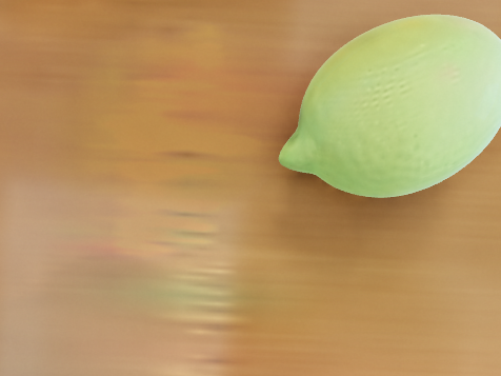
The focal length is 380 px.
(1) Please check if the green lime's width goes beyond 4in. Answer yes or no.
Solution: No.
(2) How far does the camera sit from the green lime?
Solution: Estimated at 3.4in.
